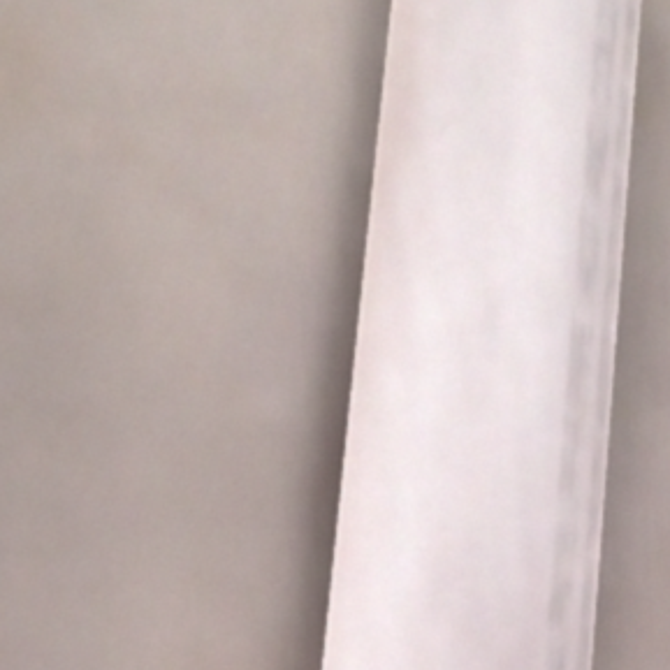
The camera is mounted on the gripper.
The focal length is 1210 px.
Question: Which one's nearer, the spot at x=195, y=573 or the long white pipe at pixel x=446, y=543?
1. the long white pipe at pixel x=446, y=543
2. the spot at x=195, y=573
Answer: 1

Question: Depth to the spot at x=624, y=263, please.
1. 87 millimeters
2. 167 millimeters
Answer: 2

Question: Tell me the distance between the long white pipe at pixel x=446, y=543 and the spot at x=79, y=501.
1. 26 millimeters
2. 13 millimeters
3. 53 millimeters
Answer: 3

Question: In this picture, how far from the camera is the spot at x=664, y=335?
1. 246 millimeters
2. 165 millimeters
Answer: 2

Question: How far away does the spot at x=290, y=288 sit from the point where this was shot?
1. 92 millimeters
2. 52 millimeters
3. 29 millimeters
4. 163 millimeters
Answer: 4

